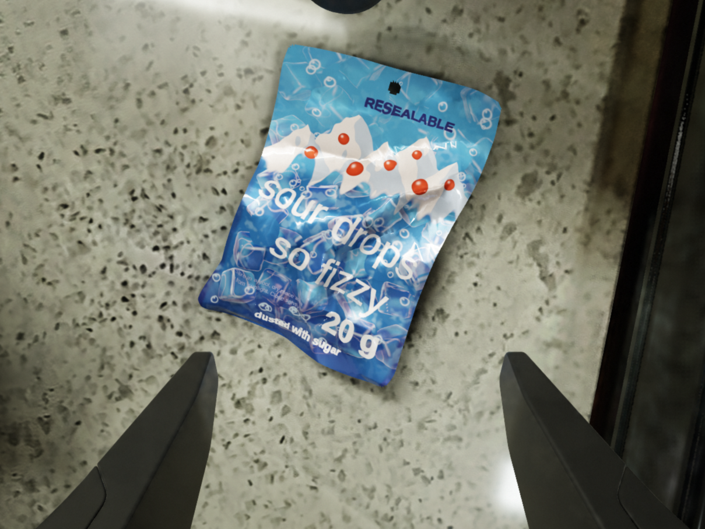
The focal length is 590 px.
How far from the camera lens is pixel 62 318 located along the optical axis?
0.236 metres

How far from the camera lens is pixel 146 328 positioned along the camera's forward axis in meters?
0.237

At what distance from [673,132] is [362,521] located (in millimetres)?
196

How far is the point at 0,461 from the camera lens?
236 mm

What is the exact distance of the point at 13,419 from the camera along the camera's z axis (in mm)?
236

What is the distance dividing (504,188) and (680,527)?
165mm

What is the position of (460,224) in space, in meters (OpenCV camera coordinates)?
(0.044, -0.016, 0.239)

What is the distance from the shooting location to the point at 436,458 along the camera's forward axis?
24.0 cm

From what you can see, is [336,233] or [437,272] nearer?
[336,233]

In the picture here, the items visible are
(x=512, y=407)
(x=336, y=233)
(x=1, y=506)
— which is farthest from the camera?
(x=1, y=506)

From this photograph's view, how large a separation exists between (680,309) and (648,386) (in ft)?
0.102

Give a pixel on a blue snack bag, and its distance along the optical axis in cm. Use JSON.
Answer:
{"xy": [330, 166], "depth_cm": 22.8}

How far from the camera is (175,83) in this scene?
0.772ft

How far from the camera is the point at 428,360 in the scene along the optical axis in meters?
0.240

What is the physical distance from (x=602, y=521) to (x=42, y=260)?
221 mm

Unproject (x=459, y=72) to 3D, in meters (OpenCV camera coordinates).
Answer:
(0.043, -0.077, 0.238)

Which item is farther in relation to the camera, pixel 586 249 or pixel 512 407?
pixel 586 249

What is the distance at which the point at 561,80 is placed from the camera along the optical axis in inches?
9.40
